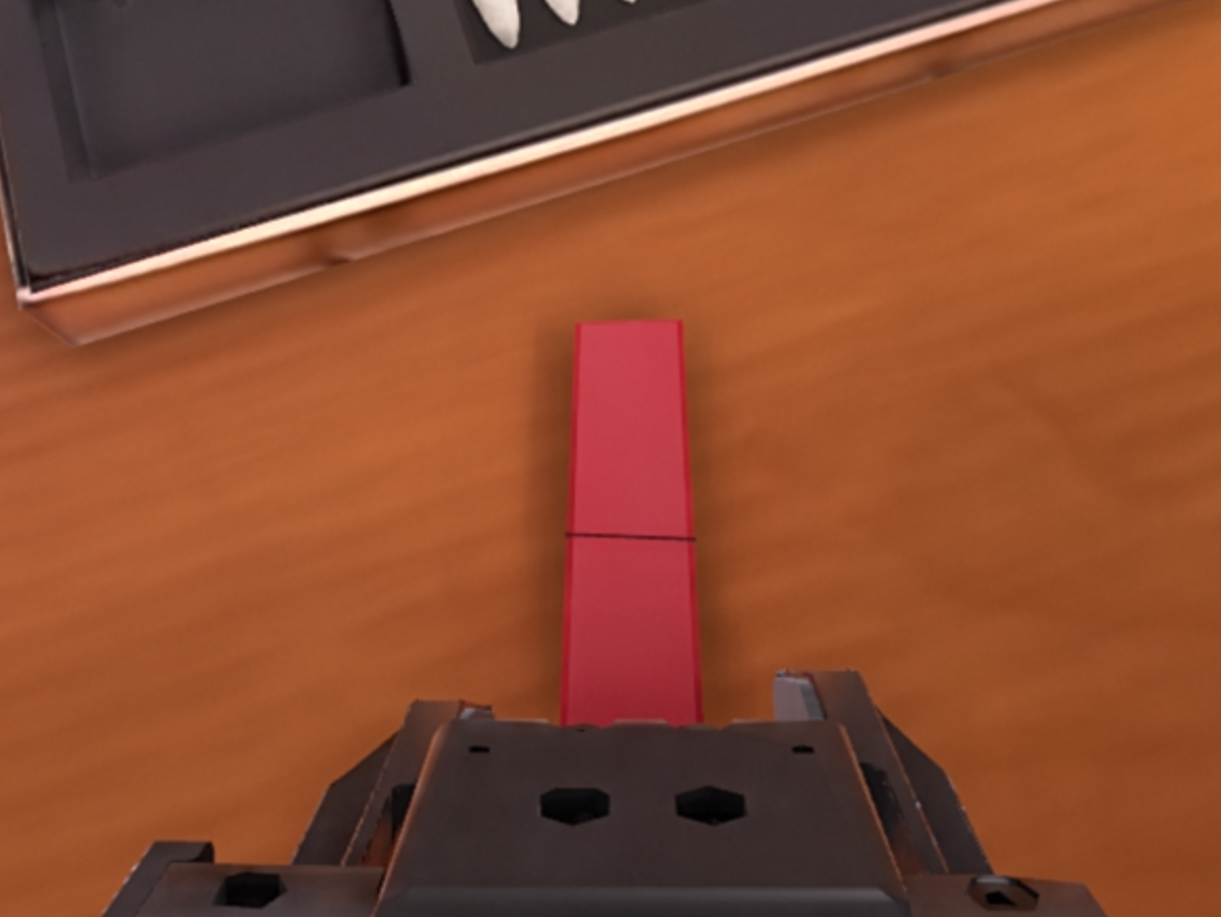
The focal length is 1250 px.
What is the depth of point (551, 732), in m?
0.103
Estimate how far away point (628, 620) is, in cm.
18.4
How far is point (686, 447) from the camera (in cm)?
19.4
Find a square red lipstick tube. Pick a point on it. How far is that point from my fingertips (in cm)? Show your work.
Where the fingertips would meet: at (635, 693), depth: about 18.6 cm
Square red lipstick tube: at (628, 467), depth: about 19.2 cm
Ahead = object depth - fingertip depth = 19.2 - 18.6 = 0.6 cm
Right of the fingertips: about -0.1 cm
Down from the fingertips: about -3.3 cm
Straight-line distance = sqrt(ahead^2 + right^2 + down^2) = sqrt(0.6^2 + (-0.1)^2 + (-3.3)^2) = 3.4 cm
